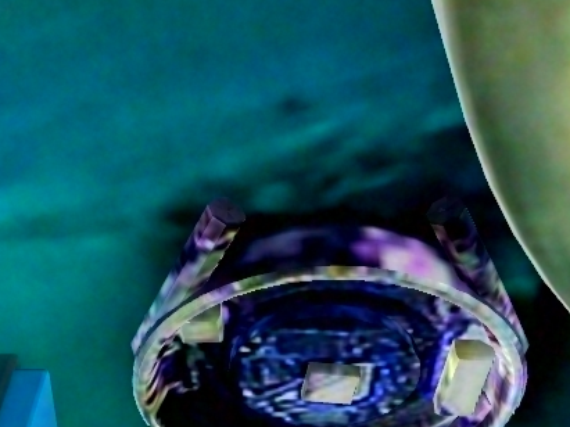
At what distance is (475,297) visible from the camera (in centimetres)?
9.9

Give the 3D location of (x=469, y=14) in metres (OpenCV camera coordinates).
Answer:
(0.007, -0.007, 0.038)

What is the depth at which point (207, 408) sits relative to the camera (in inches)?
4.68

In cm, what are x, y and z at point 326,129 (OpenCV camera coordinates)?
(0.4, -0.8, 9.4)

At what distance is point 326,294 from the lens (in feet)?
0.341

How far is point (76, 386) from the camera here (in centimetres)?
12.4

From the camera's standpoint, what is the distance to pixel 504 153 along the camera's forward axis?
4.3 cm

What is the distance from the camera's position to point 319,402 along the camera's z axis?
4.54 inches

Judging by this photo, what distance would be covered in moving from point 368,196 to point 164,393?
33 millimetres

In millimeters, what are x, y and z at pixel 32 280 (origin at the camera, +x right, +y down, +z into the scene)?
(-27, 7, 109)

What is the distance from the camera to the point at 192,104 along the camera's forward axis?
9.2cm

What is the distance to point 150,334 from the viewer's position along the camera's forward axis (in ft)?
0.337

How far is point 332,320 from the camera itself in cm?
10.4
